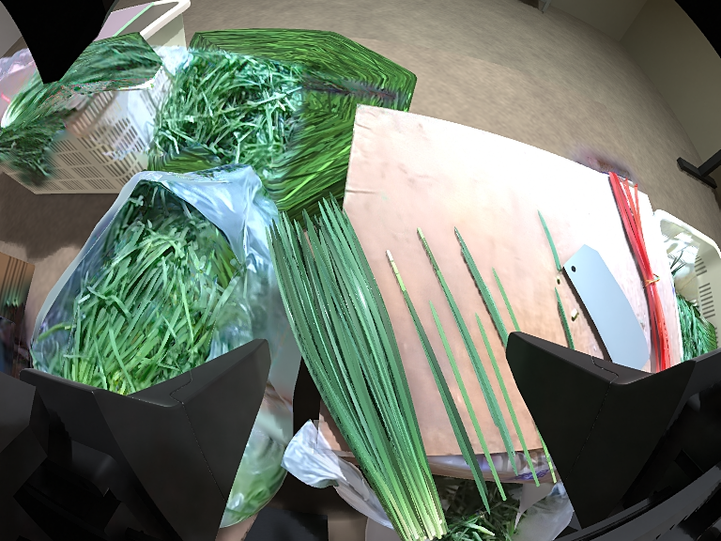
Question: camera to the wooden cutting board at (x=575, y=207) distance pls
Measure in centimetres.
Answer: ~40.2 centimetres

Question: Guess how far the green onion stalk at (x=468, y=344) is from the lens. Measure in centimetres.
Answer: ~31.1 centimetres

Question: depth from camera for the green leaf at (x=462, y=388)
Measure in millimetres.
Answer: ~296 millimetres

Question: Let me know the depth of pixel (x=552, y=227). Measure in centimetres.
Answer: ~38.1 centimetres

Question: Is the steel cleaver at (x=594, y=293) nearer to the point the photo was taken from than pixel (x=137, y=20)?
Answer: yes

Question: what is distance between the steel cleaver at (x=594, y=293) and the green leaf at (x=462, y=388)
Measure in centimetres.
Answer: ~23.1 centimetres

